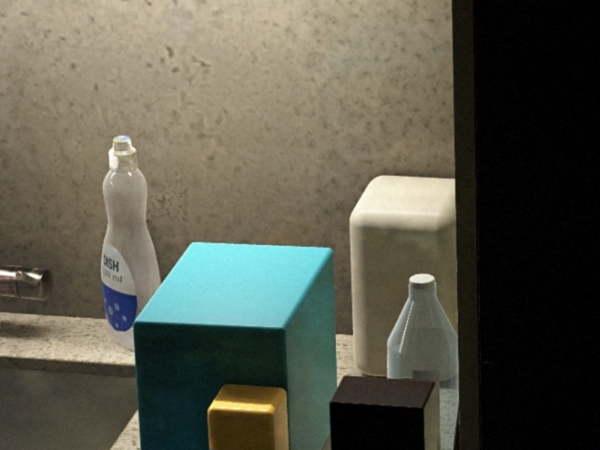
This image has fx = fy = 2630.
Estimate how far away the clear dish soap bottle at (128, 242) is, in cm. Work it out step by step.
Physical size ≈ 6.1 cm
Opposite edges: (102, 245), (151, 240)
Apparent size = √((151 − 102)² + (245 − 240)²) = 49 px
Distance = focal length × physical size ÷ apparent size = 2630 × 6.1 ÷ 49 = 327.4 cm
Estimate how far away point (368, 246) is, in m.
3.001
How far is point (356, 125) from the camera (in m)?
3.085
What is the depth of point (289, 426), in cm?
268.2
